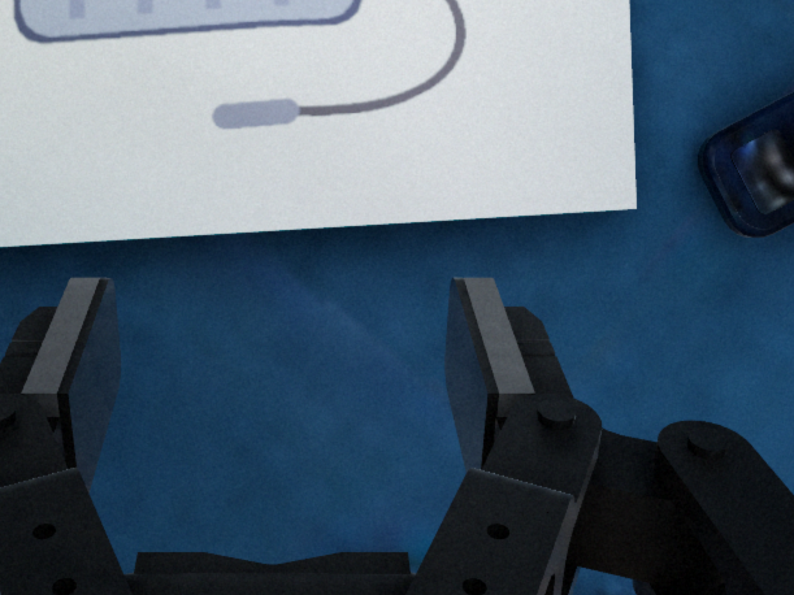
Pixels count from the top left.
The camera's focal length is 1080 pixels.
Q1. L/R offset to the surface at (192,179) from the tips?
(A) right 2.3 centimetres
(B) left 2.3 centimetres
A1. (B)

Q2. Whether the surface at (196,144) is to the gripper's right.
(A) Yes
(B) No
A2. (B)

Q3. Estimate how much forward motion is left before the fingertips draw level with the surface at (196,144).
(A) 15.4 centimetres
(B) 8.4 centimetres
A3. (B)

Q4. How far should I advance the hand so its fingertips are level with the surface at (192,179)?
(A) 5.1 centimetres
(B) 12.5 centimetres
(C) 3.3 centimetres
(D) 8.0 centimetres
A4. (D)

